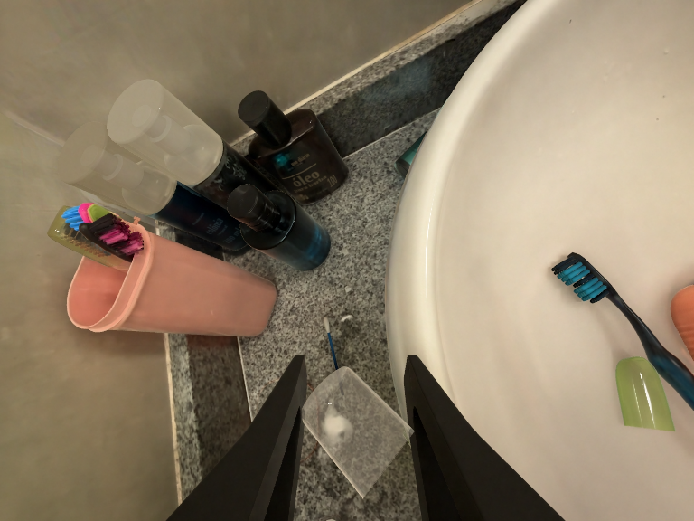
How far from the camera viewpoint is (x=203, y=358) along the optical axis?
0.839ft

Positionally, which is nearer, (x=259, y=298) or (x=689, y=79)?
(x=689, y=79)

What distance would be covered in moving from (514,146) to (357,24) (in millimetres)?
149

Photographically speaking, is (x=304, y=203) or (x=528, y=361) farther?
(x=304, y=203)

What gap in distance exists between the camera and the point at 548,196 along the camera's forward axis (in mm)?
194

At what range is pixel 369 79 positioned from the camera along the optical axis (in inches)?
9.87

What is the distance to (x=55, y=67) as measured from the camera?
188 mm

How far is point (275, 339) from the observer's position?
0.29 m

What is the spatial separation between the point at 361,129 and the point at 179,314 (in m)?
0.23

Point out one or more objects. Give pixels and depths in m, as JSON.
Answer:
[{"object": "pink toothbrush holder", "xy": [145, 302], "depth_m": 0.180}, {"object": "clear toothbrush cap", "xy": [371, 431], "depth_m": 0.084}, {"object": "dark blue bottle", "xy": [284, 232], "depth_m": 0.232}, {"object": "green toothbrush cap", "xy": [642, 384], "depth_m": 0.156}]

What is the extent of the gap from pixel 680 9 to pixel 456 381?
22.3cm

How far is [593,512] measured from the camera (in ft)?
0.47

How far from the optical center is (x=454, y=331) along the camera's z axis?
0.14m

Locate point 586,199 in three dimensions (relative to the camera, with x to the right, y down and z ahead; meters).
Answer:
(0.154, -0.039, 0.194)

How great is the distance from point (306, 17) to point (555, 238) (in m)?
0.22

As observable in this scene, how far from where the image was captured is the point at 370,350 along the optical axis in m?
0.26

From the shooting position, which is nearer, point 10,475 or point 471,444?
point 471,444

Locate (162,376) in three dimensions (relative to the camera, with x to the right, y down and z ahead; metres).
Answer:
(-0.146, 0.091, 0.236)
